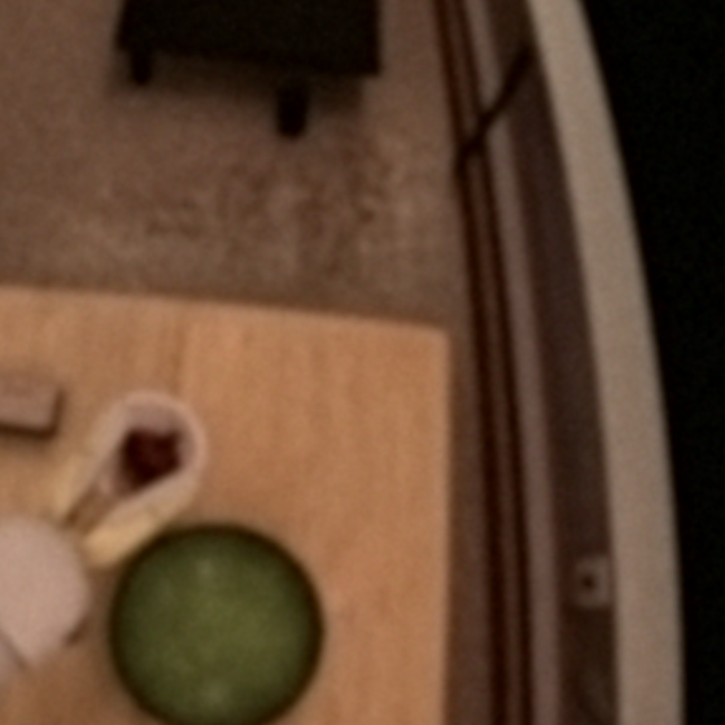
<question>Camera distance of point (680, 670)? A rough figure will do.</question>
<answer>approximately 0.88 meters</answer>
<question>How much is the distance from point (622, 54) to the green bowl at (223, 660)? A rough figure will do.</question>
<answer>approximately 1.07 meters</answer>
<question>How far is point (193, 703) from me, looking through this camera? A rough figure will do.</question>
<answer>approximately 0.69 meters</answer>
